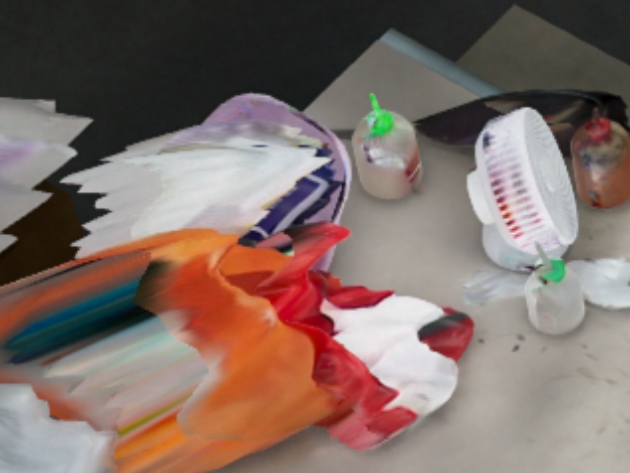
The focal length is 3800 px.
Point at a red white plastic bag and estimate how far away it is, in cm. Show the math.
Position in the image: (378, 412)
Edges: (316, 384), (411, 423)
Size in pixels = √((411 − 316)² + (423 − 384)²) = 103 px
Physical size ≈ 11.5 cm
Depth = focal length × physical size ÷ size in pixels = 3800 × 11.5 ÷ 103 = 424.3 cm
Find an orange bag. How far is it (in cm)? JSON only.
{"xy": [219, 372], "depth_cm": 418.9}
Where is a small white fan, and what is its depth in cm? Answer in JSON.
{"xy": [515, 171], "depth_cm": 423.4}
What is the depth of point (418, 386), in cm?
428.0
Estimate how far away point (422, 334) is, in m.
4.341
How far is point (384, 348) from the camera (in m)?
4.299
